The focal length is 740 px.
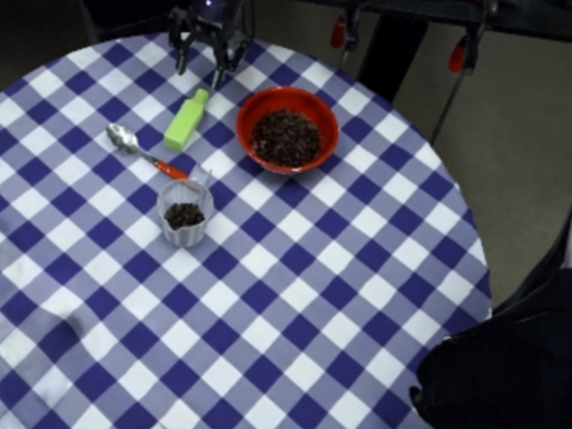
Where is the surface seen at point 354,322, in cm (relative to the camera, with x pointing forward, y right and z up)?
(112.4, 9.9, -16.0)

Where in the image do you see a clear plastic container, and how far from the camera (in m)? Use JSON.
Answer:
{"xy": [197, 193], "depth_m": 1.121}

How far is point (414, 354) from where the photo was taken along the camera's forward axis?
111.5 centimetres

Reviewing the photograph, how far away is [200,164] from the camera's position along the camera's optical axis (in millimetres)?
1214

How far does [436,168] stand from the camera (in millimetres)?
1276

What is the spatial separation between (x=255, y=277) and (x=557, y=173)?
139.5 cm

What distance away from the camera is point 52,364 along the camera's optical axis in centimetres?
102.2

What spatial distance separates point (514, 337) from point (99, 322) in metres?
0.569

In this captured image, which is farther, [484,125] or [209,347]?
[484,125]

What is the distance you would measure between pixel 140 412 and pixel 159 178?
0.378 meters

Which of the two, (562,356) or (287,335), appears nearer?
(562,356)

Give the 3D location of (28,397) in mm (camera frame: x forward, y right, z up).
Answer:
(996, -358, -255)

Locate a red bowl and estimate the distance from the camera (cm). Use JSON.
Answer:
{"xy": [292, 101], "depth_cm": 125.8}

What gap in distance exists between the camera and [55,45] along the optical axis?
2.199 m

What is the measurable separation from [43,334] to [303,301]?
1.270ft

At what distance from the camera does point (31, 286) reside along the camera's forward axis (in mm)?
1072

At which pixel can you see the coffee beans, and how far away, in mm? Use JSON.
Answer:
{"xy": [267, 142], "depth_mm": 1230}

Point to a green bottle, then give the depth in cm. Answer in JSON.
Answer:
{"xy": [176, 129], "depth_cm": 120.3}

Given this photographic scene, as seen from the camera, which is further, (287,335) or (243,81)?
(243,81)

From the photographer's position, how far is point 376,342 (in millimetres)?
1115

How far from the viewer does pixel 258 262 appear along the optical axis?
1147 millimetres
